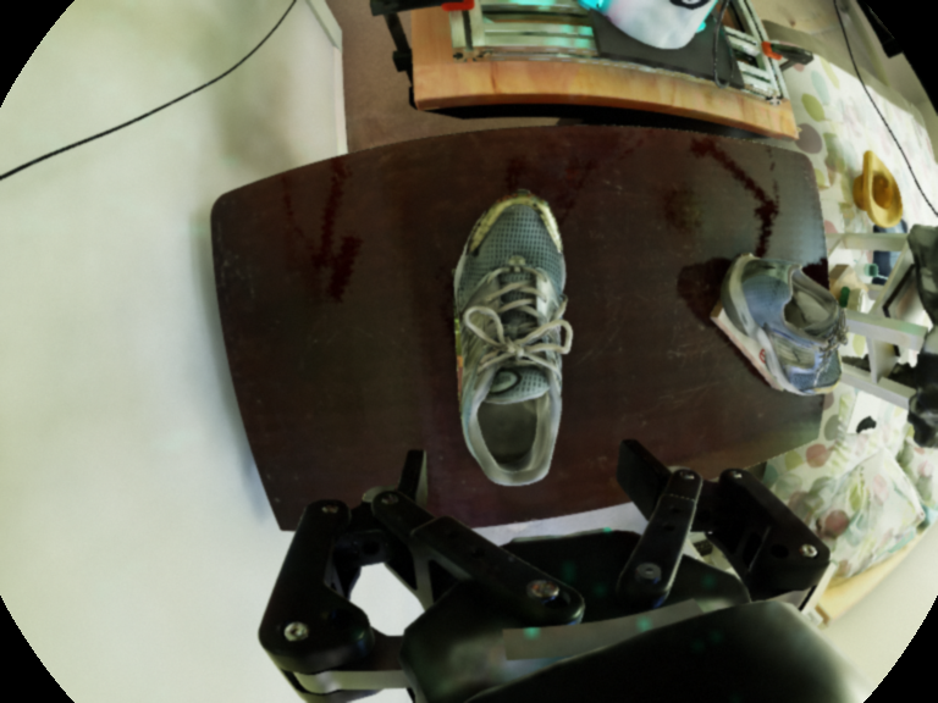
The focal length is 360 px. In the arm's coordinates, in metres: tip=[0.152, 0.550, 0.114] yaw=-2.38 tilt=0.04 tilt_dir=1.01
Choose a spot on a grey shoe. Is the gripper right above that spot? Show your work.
Grey shoe: at (785, 314)
Spot straight below the gripper: (503, 397)
Gap right in the picture ≈ 0.376 m
Gap up in the picture ≈ 0.058 m
Picture right, in the arm's axes = (cos(yaw), sin(yaw)) = (cos(-2.38), sin(-2.38)) = (-0.724, -0.690)
Picture up, in the arm's axes = (-sin(yaw), cos(yaw)) = (0.690, -0.724)
Move = gap right · picture right + gap up · picture up = 0.376 · (-0.724, -0.690) + 0.058 · (0.690, -0.724) = (-0.232, -0.301) m
Target = tip + move = (0.152, 0.550) + (-0.232, -0.301) = (-0.080, 0.249) m
Distance to move = √((-0.232)² + (-0.301)²) = 0.380 m
Lined up (within 0.02 m)? 0.380 ≥ 0.02, so no
